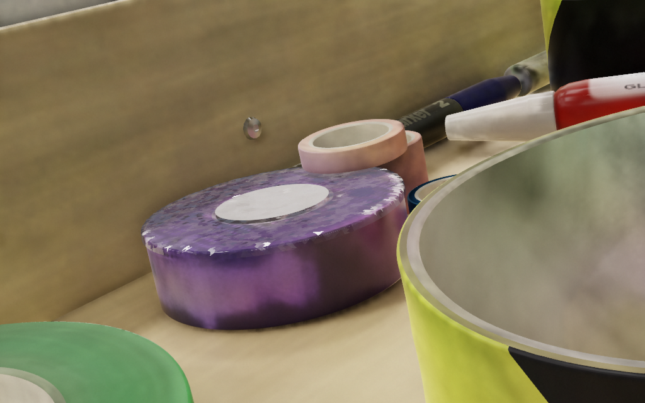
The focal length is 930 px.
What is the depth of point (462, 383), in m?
0.091
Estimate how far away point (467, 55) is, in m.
0.406
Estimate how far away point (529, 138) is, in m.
0.333
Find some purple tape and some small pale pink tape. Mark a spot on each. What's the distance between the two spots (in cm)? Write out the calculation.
Purple tape: pixel (286, 216), depth ≈ 24.0 cm
Small pale pink tape: pixel (378, 134), depth ≈ 29.5 cm
Gap in the image plane ≈ 3.7 cm
Depth gap = 29.5 − 24.0 = 5.5 cm
Total distance = √(gap in the image plane² + depth gap²) = √(3.7² + 5.5²) = 6.6 cm
